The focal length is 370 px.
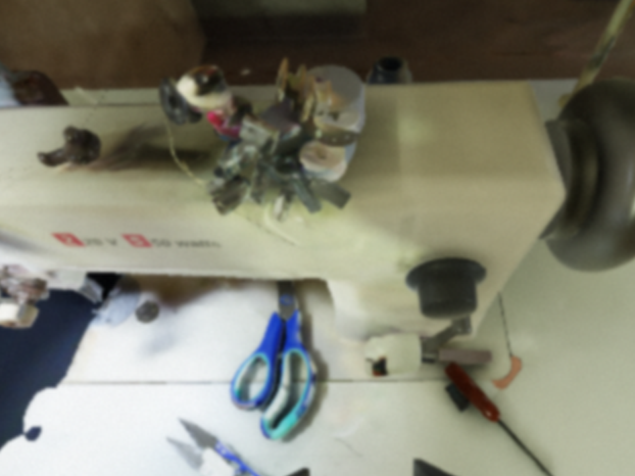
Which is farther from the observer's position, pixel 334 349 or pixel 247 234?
pixel 334 349

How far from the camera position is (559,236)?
0.708 feet

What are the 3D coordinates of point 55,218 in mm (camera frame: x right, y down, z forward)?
(-138, -8, 225)

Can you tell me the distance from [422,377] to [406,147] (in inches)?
9.36

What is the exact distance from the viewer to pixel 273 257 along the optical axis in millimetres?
235

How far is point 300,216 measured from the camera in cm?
19.6

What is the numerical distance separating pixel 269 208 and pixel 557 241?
0.625 feet

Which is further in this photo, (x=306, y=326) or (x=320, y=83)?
(x=306, y=326)

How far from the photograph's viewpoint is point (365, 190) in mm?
185

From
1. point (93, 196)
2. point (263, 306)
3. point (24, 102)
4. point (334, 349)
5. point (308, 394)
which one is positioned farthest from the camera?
point (263, 306)

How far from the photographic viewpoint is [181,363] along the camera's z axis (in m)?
0.382

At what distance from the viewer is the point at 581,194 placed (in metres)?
0.192

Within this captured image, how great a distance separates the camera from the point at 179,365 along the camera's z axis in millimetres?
381

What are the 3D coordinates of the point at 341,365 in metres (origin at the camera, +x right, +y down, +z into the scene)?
(0.027, 0.127, 0.355)

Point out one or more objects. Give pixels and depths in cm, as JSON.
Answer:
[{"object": "blue handled scissors", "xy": [285, 298], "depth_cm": 39.2}, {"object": "red screwdriver", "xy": [490, 416], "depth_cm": 29.6}, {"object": "sewing machine dial", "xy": [443, 277], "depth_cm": 21.9}, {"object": "thread snips", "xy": [208, 451], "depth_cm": 32.8}, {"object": "off-white block", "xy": [385, 353], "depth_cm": 28.3}, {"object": "white sewing machine", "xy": [500, 175], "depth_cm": 17.7}]

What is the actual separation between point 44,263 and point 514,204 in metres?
0.295

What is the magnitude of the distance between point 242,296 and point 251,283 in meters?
0.018

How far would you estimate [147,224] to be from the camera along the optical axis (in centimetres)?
21.9
